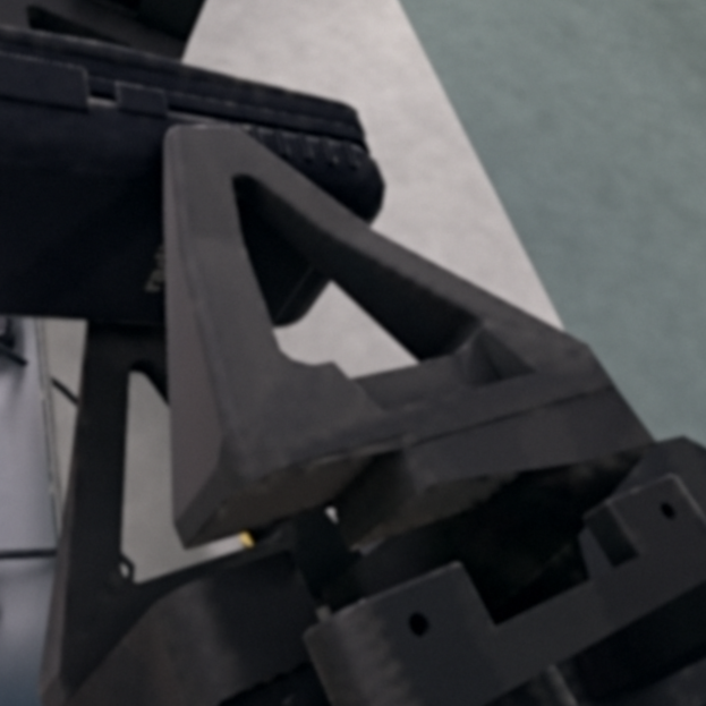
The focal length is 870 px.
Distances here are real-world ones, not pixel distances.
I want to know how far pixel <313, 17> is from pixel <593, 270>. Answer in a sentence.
distance from pixel <313, 17> to pixel <593, 270> is roughly 89.3 centimeters
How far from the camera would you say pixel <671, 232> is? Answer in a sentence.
The depth of pixel <671, 232> is 181.0 centimeters.
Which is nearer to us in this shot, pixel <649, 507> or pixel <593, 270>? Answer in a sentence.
Of the two, pixel <649, 507> and pixel <593, 270>, the one nearest the camera is pixel <649, 507>.
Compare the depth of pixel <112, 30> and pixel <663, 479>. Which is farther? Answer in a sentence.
Of the two, pixel <112, 30> and pixel <663, 479>, the farther is pixel <112, 30>.
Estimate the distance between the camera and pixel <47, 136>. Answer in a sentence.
The distance from the camera to pixel <47, 136> is 13.9 centimeters.
